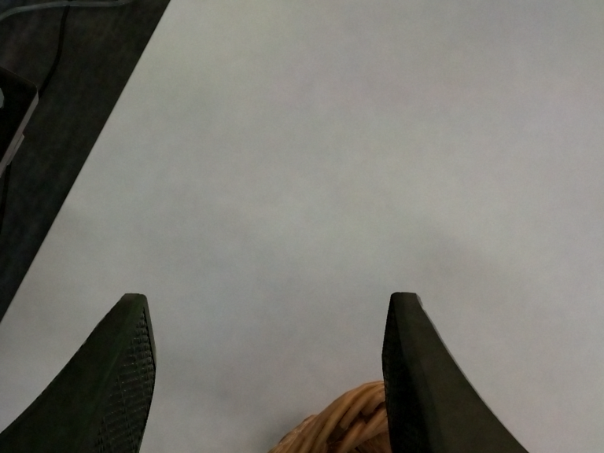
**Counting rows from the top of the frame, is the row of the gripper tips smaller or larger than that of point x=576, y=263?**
The row number is larger for the gripper tips.

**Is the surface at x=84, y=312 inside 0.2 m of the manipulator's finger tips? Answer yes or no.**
yes

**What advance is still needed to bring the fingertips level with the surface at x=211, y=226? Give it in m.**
Something like 0.094 m.

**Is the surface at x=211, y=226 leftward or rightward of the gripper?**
Confirmed: left.

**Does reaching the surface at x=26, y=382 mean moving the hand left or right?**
The answer is left.

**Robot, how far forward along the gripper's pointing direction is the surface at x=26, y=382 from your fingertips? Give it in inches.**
Still 1.8 in.

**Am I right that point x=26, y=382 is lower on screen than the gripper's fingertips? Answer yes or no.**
Yes.

